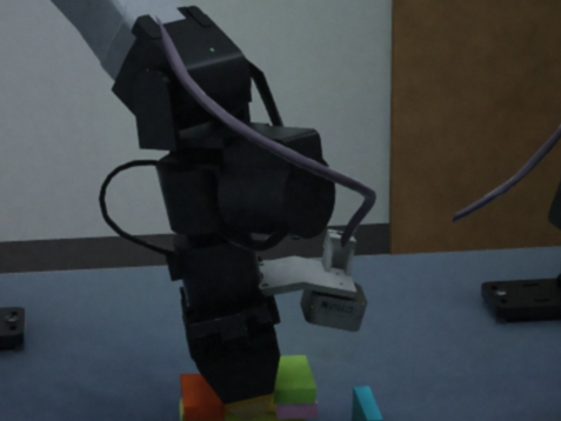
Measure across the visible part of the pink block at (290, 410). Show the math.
Actual span: about 3.0 cm
Endpoints: (276, 412), (317, 408)
Span in the image = sqrt((317 - 276)^2 + (412 - 408)^2) = 41 px
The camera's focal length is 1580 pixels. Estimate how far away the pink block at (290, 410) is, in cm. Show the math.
Distance = focal length * actual span / span in the image = 1580 * 3.0 / 41 = 115.6 cm
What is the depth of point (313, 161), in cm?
101.8
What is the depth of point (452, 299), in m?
1.486
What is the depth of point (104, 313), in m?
1.465
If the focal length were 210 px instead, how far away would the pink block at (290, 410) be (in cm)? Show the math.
Distance = focal length * actual span / span in the image = 210 * 3.0 / 41 = 15.4 cm
